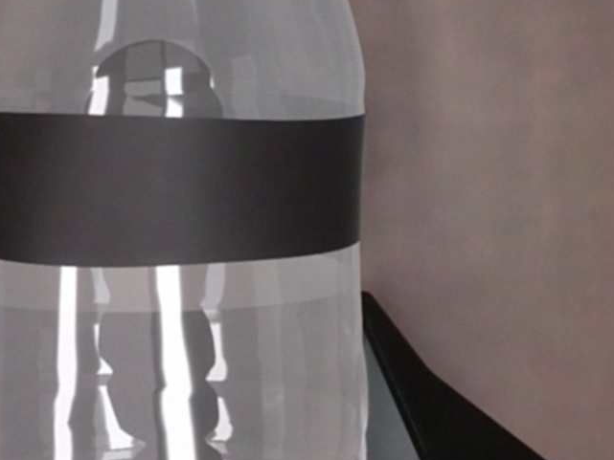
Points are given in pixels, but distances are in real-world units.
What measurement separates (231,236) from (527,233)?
3.01 inches

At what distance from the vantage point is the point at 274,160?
145 mm

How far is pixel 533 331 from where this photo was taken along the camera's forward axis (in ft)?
0.684

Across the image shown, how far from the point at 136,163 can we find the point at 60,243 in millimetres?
13

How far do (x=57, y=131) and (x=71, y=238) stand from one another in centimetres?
1.3

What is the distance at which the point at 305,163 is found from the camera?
0.149 m

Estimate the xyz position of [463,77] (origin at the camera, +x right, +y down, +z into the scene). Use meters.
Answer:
(0.025, -0.025, 0.200)

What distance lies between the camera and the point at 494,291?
0.207m

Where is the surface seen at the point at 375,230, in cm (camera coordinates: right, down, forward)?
(1.1, 0.0, 20.2)

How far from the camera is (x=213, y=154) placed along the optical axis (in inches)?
5.53

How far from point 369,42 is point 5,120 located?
7.6cm

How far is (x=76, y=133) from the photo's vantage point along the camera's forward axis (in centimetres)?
13.7

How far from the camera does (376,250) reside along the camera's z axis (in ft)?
0.666

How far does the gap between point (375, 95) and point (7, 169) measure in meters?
0.076

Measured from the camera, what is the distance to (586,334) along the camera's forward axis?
0.210m

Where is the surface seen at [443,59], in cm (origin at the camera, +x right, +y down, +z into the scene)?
(2.2, -2.8, 19.9)

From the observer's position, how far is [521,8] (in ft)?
0.654
